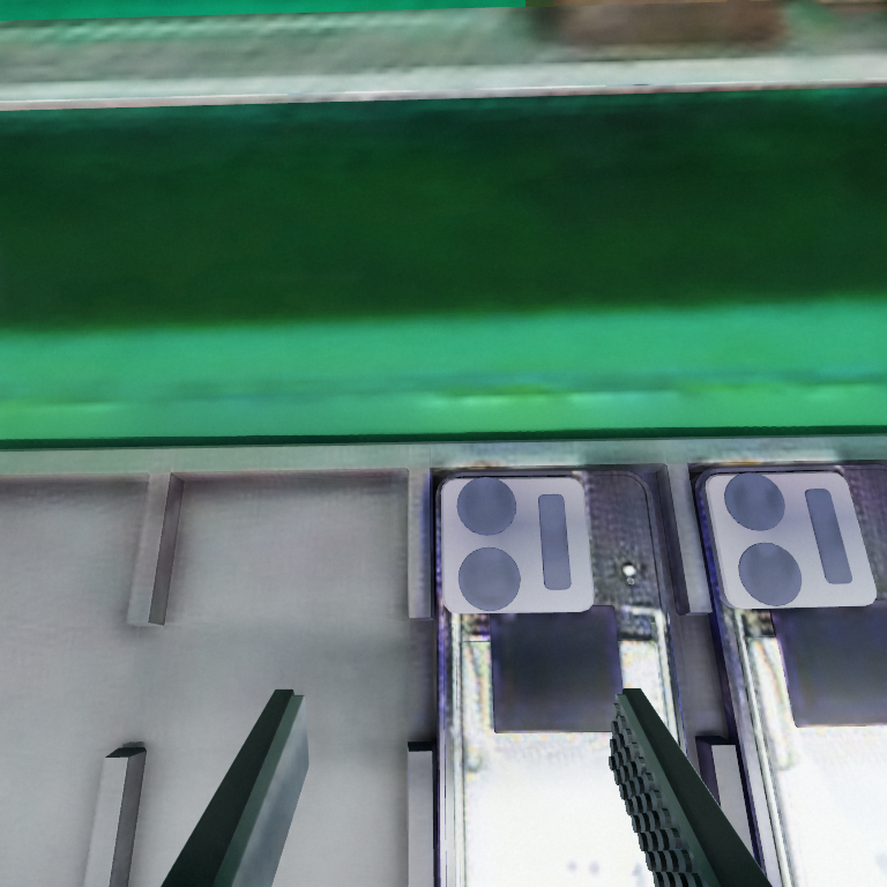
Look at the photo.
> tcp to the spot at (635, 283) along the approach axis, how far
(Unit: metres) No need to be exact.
about 0.14 metres
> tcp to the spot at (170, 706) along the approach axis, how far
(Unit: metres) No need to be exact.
about 0.03 metres
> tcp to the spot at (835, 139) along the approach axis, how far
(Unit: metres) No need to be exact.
about 0.18 metres
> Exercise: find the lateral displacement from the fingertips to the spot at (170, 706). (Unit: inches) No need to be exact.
left by 4 inches
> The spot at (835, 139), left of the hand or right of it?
right
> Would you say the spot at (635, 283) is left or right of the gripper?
right
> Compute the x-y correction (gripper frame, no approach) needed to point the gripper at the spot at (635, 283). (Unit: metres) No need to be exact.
right by 0.09 metres, up by 0.12 metres
